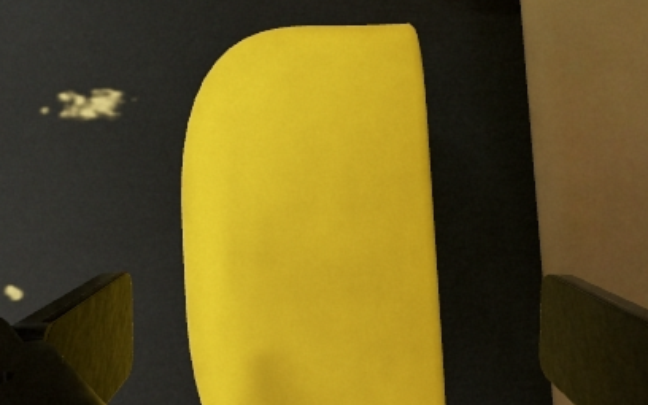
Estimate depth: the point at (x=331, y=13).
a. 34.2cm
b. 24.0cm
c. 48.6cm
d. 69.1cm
b.

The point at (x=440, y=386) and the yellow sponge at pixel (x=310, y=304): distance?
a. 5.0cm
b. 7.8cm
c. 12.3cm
a.

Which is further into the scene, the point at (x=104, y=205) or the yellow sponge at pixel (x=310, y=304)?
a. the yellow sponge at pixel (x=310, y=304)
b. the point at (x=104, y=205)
b.

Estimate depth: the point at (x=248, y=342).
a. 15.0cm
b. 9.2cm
a.

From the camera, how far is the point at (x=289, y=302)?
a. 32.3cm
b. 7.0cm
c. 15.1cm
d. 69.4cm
c.

